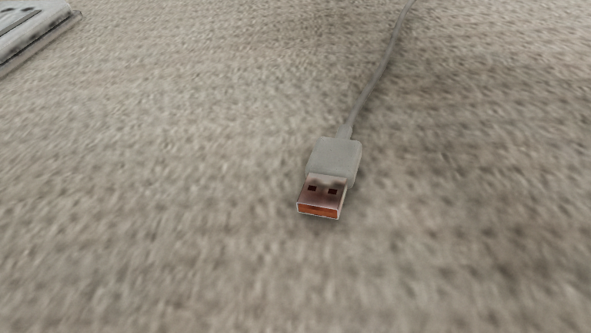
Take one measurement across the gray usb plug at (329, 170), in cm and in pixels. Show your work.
Physical span ≈ 1.5 cm
Endpoints: (307, 164), (355, 177)
Span in pixels = √((355 - 307)² + (177 - 164)²) = 50 px
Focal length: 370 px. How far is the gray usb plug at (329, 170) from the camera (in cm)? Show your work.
Depth = focal length × physical span / span in pixels = 370 × 1.5 / 50 = 11.1 cm
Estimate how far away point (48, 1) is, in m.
0.241
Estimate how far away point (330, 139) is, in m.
0.118
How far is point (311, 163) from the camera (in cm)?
11.1
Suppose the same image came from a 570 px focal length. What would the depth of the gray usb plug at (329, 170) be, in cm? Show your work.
Depth = focal length × physical span / span in pixels = 570 × 1.5 / 50 = 17.1 cm
